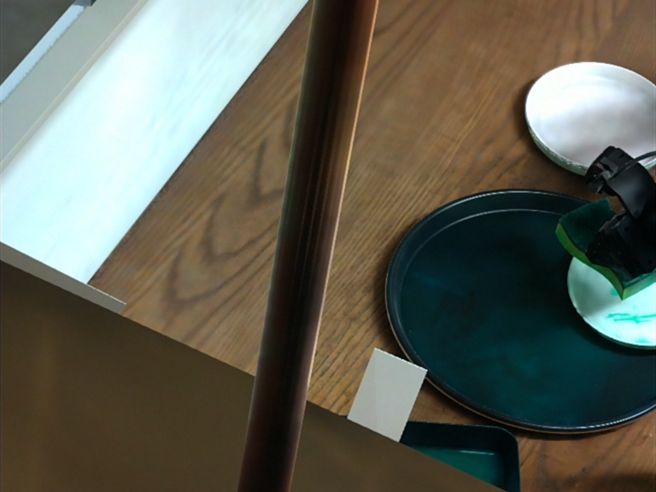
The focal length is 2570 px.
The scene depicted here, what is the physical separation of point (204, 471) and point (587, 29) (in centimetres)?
130.1

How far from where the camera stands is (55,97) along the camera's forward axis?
2551mm

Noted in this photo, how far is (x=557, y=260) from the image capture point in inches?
118.01

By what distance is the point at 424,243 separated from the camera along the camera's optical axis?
2989mm

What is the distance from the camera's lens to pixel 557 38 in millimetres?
3266

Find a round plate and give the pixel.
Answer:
(553, 156)

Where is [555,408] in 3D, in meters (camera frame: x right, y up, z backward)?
(0.252, -0.180, -2.844)

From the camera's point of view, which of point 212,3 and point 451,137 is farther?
point 451,137

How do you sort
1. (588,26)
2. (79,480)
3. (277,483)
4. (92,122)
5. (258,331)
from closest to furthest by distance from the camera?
1. (277,483)
2. (79,480)
3. (92,122)
4. (258,331)
5. (588,26)

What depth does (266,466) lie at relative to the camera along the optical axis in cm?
202.6

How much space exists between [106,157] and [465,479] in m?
0.887

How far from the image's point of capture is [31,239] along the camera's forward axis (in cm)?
265.7

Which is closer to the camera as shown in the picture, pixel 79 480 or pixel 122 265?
pixel 79 480

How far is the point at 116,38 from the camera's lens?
104.26 inches

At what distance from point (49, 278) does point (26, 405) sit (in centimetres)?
16.8

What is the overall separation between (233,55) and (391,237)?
0.291 m

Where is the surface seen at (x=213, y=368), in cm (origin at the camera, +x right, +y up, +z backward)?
(-9.1, -9.8, -205.8)

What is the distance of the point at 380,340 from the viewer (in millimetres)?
2885
